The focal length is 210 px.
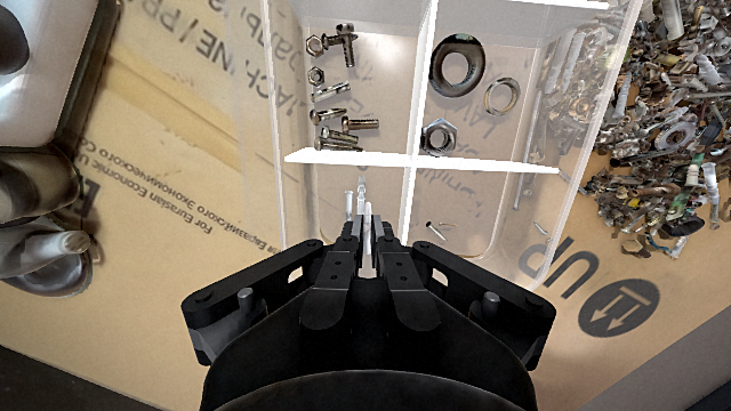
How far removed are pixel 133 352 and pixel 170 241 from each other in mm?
160

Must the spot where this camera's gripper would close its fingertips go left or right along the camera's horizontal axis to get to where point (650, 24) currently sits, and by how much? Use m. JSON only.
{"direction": "right", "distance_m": 0.208}

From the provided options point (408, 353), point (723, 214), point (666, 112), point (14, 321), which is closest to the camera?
point (408, 353)

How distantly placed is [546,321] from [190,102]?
25.0 centimetres

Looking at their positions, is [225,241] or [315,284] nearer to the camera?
[315,284]

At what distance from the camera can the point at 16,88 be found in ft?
0.445

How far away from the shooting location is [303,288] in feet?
0.351

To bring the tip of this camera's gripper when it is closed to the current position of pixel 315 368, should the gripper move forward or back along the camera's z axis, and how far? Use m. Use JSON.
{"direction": "back", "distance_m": 0.102}

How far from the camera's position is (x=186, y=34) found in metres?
0.154

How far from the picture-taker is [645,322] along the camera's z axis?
239mm

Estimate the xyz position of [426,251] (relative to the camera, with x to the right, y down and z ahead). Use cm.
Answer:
(3.0, 2.3, 10.5)

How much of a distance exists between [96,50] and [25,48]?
3.6 centimetres

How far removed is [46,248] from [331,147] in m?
0.248

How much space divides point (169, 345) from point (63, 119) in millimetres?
239

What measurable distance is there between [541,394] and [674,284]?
0.191m

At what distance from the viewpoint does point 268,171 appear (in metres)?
0.187

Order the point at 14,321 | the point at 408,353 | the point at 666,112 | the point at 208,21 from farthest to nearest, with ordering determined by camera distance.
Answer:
the point at 14,321
the point at 666,112
the point at 208,21
the point at 408,353

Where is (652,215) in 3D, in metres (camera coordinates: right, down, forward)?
(0.264, 0.009, 0.197)

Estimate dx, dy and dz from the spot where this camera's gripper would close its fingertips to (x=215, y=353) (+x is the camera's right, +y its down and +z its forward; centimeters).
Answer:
(-4.5, 2.5, -9.2)

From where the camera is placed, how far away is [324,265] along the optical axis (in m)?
0.084

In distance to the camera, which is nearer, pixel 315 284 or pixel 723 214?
pixel 315 284

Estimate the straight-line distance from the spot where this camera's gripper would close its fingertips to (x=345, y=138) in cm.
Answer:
7.4

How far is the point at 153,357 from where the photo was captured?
0.248m

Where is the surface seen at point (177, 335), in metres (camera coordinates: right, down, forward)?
(-0.209, 0.144, 0.238)

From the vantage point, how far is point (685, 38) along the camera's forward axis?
15.5 cm

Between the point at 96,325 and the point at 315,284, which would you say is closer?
the point at 315,284

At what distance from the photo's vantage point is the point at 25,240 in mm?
170
